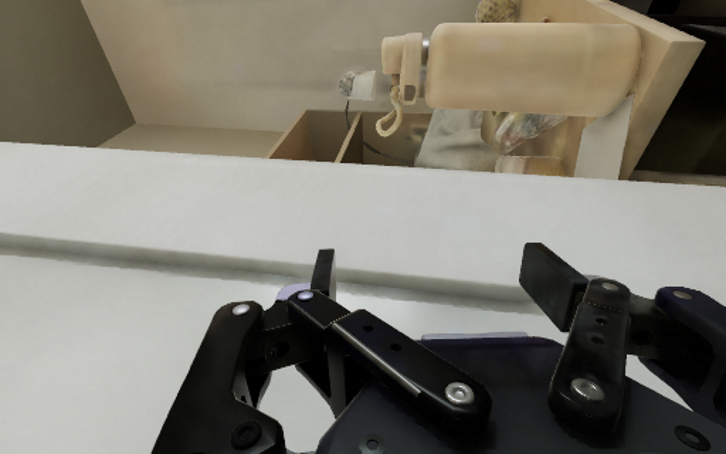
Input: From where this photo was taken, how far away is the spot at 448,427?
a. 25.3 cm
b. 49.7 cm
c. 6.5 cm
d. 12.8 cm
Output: c.
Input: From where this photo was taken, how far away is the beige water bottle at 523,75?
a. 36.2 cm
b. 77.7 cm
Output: a.
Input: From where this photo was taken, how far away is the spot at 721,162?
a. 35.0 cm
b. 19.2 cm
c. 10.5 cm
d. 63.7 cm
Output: d.
